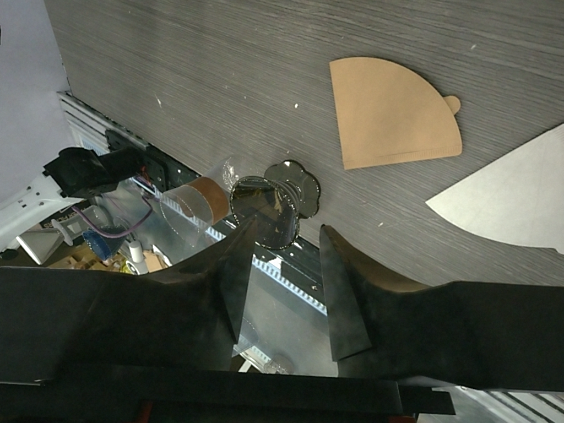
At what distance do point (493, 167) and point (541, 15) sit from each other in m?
0.11

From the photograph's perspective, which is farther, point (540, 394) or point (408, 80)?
point (540, 394)

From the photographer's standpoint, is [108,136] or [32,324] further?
[108,136]

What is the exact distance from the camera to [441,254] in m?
0.29

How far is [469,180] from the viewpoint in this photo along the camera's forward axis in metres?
0.24

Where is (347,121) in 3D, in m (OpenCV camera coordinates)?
(0.075, -0.102, 0.275)

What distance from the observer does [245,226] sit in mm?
126

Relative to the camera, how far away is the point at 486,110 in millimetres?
212

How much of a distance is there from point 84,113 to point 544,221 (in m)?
0.87

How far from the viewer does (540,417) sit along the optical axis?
1.075ft

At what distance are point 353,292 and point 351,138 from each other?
0.24 meters

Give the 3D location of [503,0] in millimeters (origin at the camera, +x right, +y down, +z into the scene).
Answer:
(164, -156, 180)

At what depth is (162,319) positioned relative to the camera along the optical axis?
0.157 feet

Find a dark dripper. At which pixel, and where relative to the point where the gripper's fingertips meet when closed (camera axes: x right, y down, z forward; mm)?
(291, 180), offset (10, -48, 198)

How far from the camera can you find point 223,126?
1.248 feet

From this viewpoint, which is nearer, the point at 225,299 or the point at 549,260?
the point at 225,299

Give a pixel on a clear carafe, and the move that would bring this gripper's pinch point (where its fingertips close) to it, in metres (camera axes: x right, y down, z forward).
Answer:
[212, 191], offset (-0.096, -0.032, 0.181)

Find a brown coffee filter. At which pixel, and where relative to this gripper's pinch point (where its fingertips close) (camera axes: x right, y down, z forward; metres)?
(388,92), offset (0.102, -0.123, 0.097)

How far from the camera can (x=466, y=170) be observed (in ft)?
0.79
